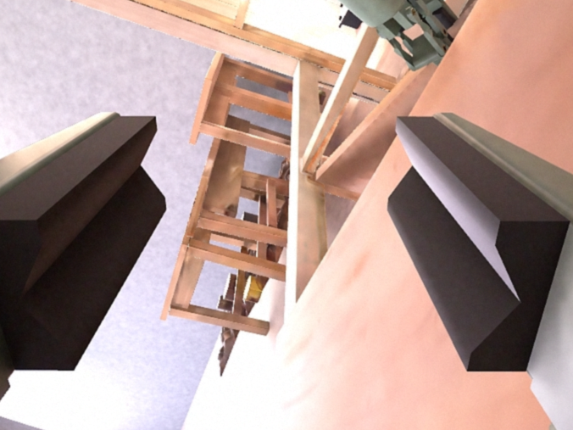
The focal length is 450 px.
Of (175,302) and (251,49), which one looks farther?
(175,302)

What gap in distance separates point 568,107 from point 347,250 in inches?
8.19

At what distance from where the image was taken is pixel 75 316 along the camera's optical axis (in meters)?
0.060

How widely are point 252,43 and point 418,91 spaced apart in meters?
0.658

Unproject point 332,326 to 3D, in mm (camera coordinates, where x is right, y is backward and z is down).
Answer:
(35, -346, 85)

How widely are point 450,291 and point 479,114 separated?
0.629 feet

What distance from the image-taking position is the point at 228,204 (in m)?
1.727

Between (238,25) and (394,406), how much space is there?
3.146 feet

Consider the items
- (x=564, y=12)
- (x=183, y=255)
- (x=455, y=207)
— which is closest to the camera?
(x=455, y=207)

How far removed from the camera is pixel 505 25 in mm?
229

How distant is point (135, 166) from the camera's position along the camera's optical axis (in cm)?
9.0

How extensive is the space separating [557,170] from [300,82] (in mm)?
955

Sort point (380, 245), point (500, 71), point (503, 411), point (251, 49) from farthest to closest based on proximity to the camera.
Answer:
point (251, 49) > point (380, 245) > point (500, 71) > point (503, 411)

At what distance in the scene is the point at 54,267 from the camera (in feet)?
0.199

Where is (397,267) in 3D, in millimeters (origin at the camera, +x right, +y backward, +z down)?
(66, -272, 31)

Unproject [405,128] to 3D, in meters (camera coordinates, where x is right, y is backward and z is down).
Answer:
(0.023, -0.086, -0.017)

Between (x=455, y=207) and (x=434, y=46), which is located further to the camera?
(x=434, y=46)

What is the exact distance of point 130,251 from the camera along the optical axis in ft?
0.258

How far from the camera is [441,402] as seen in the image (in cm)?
19.9

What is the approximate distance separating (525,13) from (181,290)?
174.2cm

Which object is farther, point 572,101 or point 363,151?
point 363,151

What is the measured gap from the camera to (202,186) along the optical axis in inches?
59.17

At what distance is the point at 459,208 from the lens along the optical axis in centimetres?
6.1
